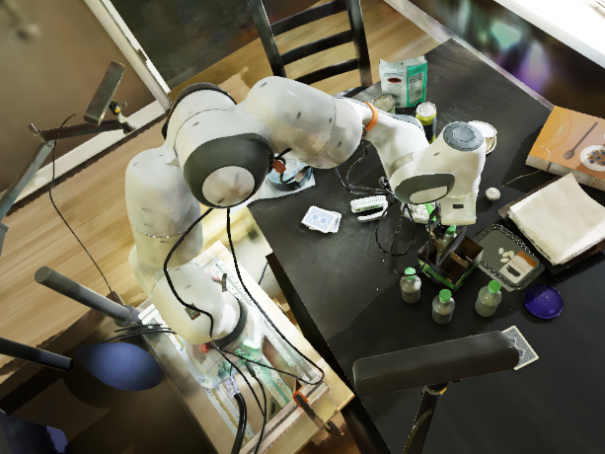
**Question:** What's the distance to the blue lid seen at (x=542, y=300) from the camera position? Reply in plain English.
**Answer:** 1.071 m or so.

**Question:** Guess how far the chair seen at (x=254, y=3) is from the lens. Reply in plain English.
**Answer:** Around 1.592 m.

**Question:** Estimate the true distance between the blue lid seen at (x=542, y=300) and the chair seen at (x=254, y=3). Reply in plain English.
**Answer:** They're about 1.368 m apart.

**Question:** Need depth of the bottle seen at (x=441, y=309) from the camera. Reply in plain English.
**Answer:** The depth is 1.017 m.

